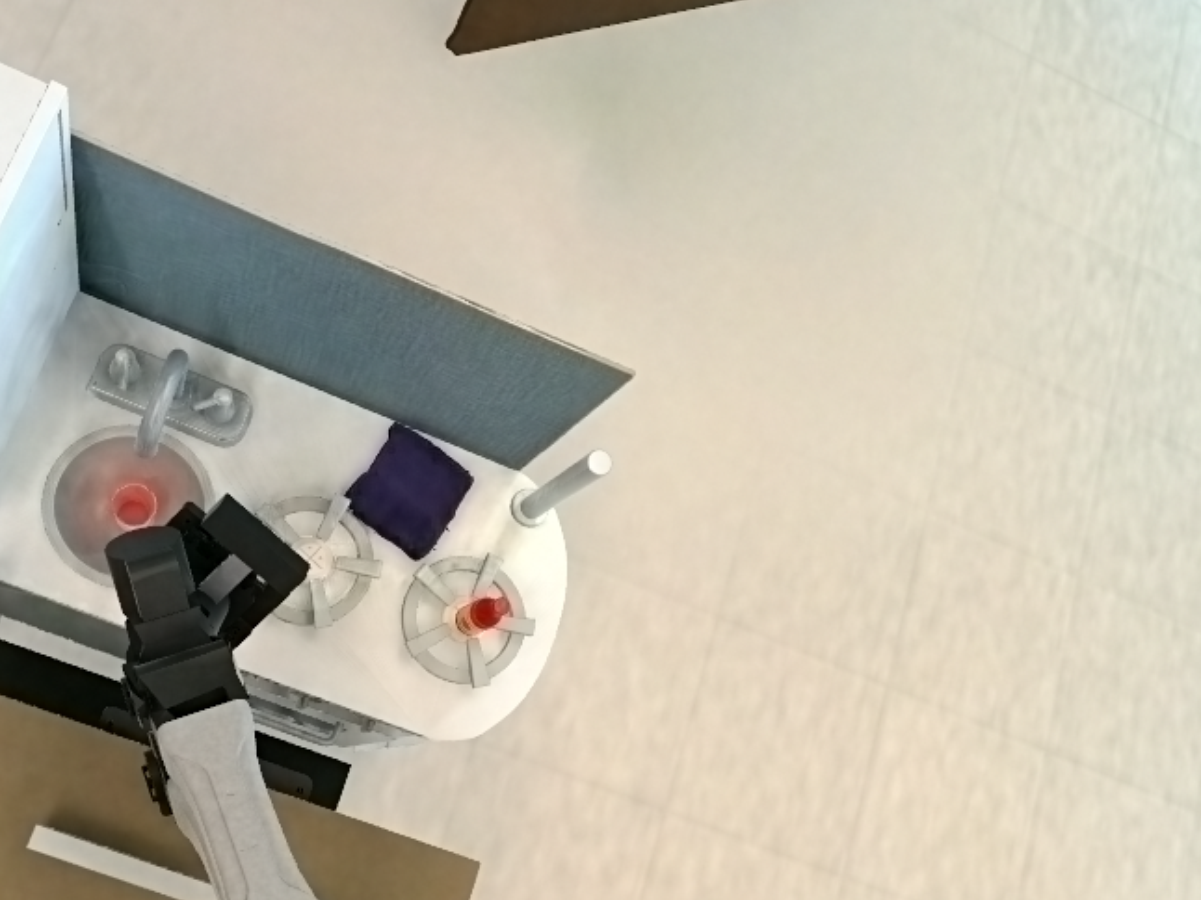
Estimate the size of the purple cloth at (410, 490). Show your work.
True size ≈ 11.3 cm
Edge pixels: (380, 535), (440, 449)
Size in pixels = √((440 − 380)² + (535 − 449)²) = 105 px
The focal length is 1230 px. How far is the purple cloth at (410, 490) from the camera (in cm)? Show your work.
Depth = focal length × true size / size in pixels = 1230 × 11.3 / 105 = 132.4 cm
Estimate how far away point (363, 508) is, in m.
1.250
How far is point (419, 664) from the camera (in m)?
1.243
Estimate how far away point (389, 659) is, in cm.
123.5
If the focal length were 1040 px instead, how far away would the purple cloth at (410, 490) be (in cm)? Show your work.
Depth = focal length × true size / size in pixels = 1040 × 11.3 / 105 = 111.9 cm
